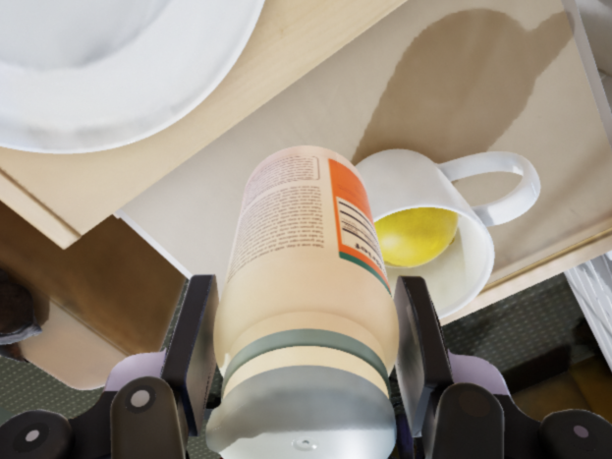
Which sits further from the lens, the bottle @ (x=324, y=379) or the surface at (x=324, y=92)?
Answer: The surface at (x=324, y=92).
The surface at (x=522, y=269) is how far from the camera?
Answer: 390 mm.
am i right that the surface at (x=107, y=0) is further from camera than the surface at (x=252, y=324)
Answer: Yes.
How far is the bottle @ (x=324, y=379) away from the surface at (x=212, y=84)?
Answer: 196 mm.
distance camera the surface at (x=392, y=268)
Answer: 327 mm.
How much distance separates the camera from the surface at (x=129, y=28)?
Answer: 235 mm.
